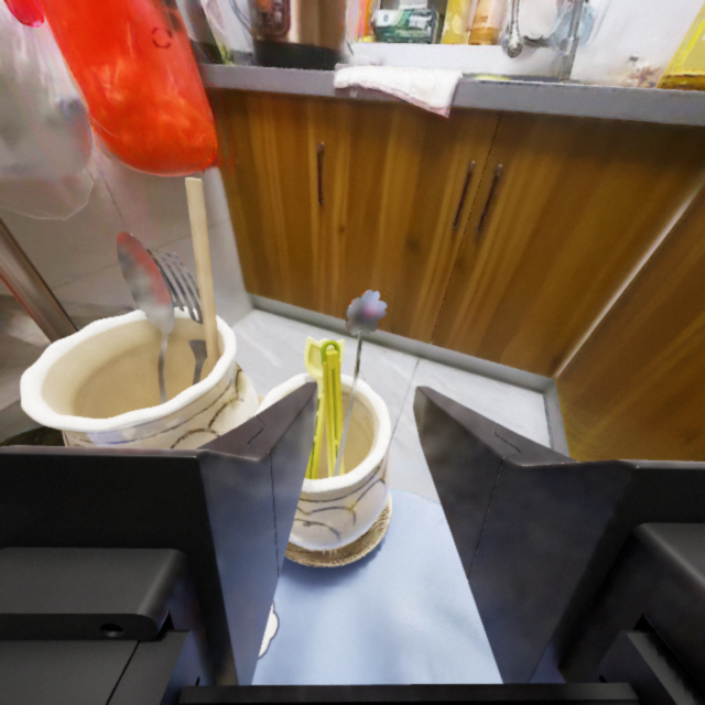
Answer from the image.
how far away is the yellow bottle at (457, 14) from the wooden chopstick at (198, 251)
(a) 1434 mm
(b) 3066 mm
(a) 1434 mm
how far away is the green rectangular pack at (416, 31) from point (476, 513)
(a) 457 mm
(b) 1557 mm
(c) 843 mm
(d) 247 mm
(b) 1557 mm
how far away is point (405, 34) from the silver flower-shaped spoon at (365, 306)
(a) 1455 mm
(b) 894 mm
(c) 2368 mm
(a) 1455 mm
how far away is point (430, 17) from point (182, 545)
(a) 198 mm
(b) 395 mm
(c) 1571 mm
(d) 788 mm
(c) 1571 mm
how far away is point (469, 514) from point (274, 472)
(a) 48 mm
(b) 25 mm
(a) 48 mm
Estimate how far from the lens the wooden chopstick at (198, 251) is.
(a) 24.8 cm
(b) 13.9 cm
(b) 13.9 cm
